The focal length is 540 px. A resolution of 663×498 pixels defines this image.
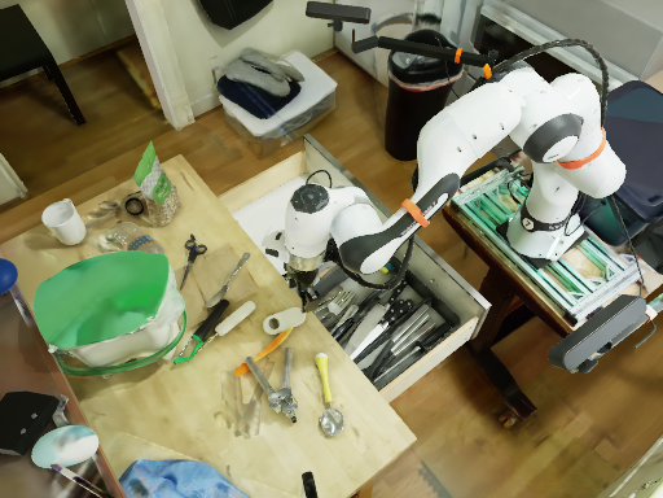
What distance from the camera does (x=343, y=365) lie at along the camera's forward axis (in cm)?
122.7

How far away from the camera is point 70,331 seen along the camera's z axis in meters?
1.03

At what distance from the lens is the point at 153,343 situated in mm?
1135

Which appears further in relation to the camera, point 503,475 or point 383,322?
point 503,475

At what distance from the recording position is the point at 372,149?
287.2cm

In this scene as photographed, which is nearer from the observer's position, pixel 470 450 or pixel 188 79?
pixel 470 450

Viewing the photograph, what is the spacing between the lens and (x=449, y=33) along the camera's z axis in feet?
8.77

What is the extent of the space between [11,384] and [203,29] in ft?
6.99

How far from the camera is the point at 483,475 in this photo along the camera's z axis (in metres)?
1.93

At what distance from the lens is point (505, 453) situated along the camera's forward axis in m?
1.97

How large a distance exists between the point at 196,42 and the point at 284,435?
220.2 cm

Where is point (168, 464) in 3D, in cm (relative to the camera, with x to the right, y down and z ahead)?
(-33.2, 44.0, 110.3)

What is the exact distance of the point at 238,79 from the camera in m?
2.84

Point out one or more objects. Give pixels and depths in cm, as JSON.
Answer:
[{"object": "white bottle opener", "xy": [293, 313], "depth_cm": 129.4}, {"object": "black case", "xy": [23, 410], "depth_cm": 97.5}, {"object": "kitchen knife", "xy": [363, 333], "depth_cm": 145.2}, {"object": "white mug", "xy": [67, 231], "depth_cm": 137.7}]

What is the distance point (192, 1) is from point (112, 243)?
1.61m

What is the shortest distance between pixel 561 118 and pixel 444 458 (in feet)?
4.66

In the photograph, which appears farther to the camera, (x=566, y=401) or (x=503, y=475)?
(x=566, y=401)

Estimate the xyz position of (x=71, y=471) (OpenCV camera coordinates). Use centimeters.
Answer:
(-45.8, 39.2, 95.2)
